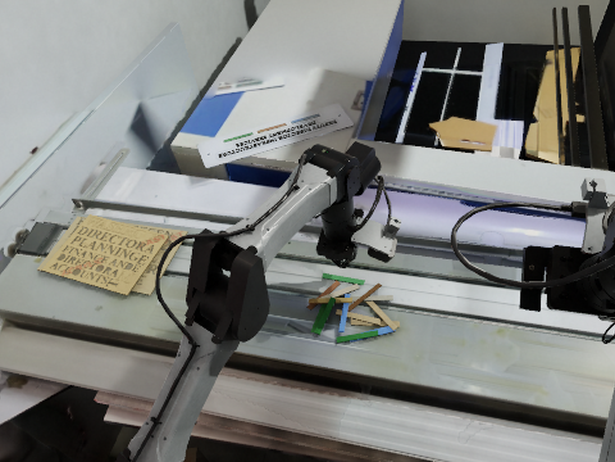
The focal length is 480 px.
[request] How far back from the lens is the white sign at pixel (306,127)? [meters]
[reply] around 1.369 meters
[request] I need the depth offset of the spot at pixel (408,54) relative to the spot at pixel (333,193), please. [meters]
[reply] around 1.432 meters
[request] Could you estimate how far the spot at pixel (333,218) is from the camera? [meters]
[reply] around 0.781 meters
